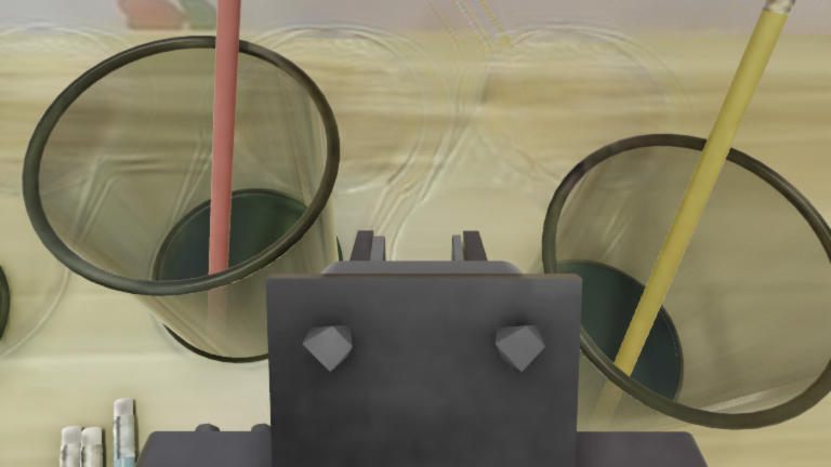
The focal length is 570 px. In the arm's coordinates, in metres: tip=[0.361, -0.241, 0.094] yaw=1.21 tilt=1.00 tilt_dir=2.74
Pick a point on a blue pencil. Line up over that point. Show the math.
Blue pencil: at (123, 411)
Where the gripper would land: (401, 355)
Gap right in the picture ≈ -0.109 m
Gap up in the picture ≈ -0.025 m
Picture right, in the arm's axes = (cos(yaw), sin(yaw)) = (cos(1.21), sin(1.21)) = (0.353, 0.936)
Picture up, in the arm's axes = (-sin(yaw), cos(yaw)) = (-0.936, 0.353)
Move = gap right × picture right + gap up × picture up = -0.109 × (0.353, 0.936) + (-0.025) × (-0.936, 0.353) = (-0.015, -0.111) m
Goal = tip + move = (0.361, -0.241) + (-0.015, -0.111) = (0.346, -0.352) m
Distance to move = √((-0.015)² + (-0.111)²) = 0.112 m
Already lined up (within 0.02 m)? 0.112 ≥ 0.02, so no
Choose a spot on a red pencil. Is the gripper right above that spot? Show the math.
Red pencil: at (222, 102)
Where the gripper would land: (401, 355)
Gap right in the picture ≈ -0.065 m
Gap up in the picture ≈ 0.062 m
Picture right, in the arm's axes = (cos(yaw), sin(yaw)) = (cos(1.21), sin(1.21)) = (0.353, 0.936)
Picture up, in the arm's axes = (-sin(yaw), cos(yaw)) = (-0.936, 0.353)
Move = gap right × picture right + gap up × picture up = -0.065 × (0.353, 0.936) + 0.062 × (-0.936, 0.353) = (-0.081, -0.039) m
Goal = tip + move = (0.361, -0.241) + (-0.081, -0.039) = (0.280, -0.280) m
Distance to move = √((-0.081)² + (-0.039)²) = 0.090 m
Lined up (within 0.02 m)? 0.090 ≥ 0.02, so no
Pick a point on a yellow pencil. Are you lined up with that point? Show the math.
Yellow pencil: at (712, 163)
Where the gripper would land: (401, 355)
Gap right in the picture ≈ 0.092 m
Gap up in the picture ≈ 0.038 m
Picture right, in the arm's axes = (cos(yaw), sin(yaw)) = (cos(1.21), sin(1.21)) = (0.353, 0.936)
Picture up, in the arm's axes = (-sin(yaw), cos(yaw)) = (-0.936, 0.353)
Move = gap right × picture right + gap up × picture up = 0.092 × (0.353, 0.936) + 0.038 × (-0.936, 0.353) = (-0.003, 0.100) m
Goal = tip + move = (0.361, -0.241) + (-0.003, 0.100) = (0.358, -0.141) m
Distance to move = √((-0.003)² + 0.100²) = 0.100 m
Lined up (within 0.02 m)? 0.100 ≥ 0.02, so no
